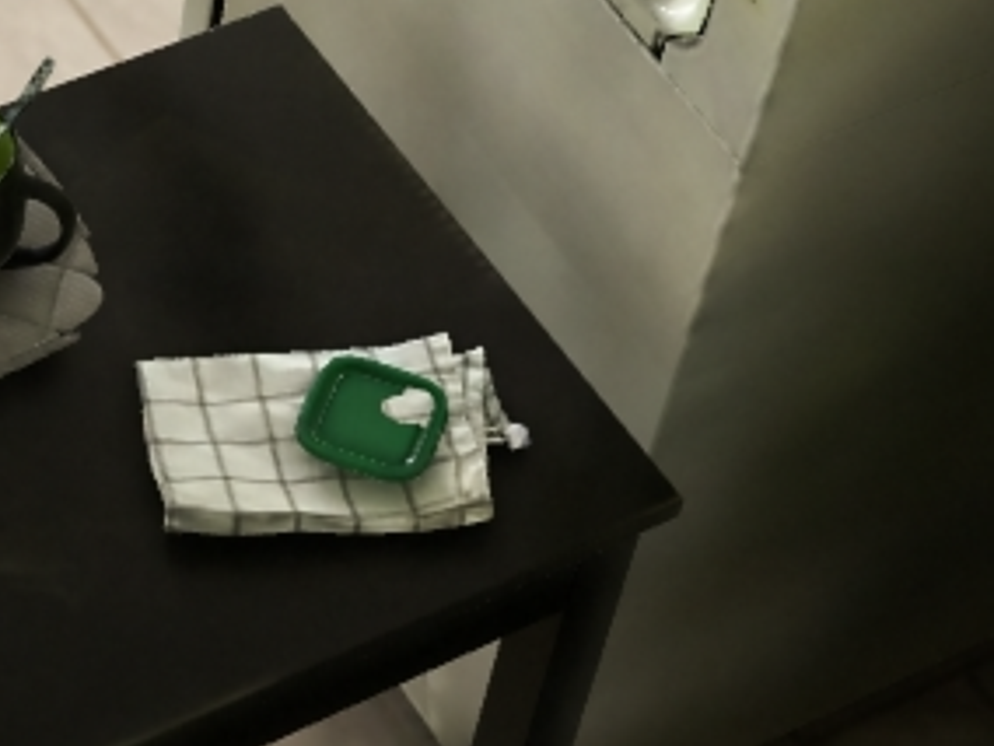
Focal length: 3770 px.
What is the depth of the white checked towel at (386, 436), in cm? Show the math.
Real size: about 25.2 cm
Edge pixels: (151, 458), (521, 424)
Apparent size = sqrt((521 - 151)^2 + (458 - 424)^2) = 372 px
Depth = focal length * real size / apparent size = 3770 * 25.2 / 372 = 255.4 cm
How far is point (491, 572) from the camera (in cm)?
241.4
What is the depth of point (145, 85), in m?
2.65
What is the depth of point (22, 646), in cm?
234.1
